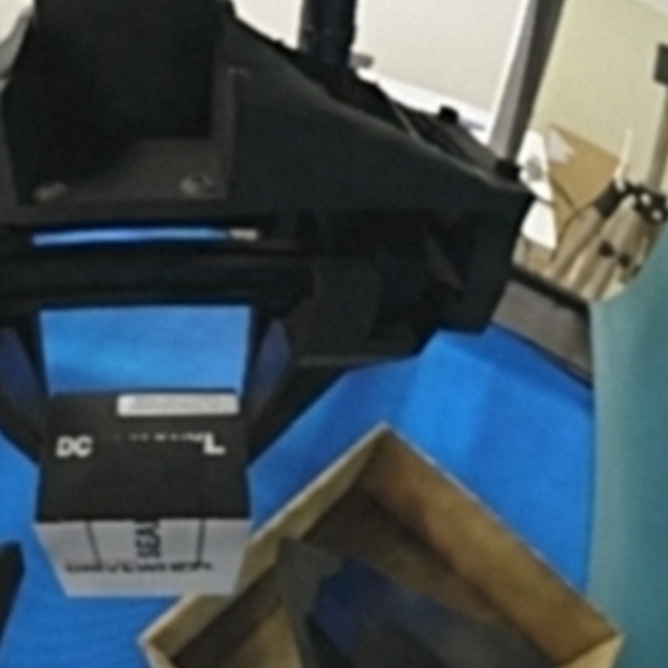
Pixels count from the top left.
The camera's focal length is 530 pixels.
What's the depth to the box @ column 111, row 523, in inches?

Around 4.7in.

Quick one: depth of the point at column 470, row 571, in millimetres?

351mm.

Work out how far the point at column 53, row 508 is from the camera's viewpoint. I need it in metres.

Roughly 0.117m from the viewpoint.

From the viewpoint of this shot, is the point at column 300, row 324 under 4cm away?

Nope.

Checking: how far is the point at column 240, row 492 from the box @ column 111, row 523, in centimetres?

approx 3.5cm

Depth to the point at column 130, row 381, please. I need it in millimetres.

That's 418mm.

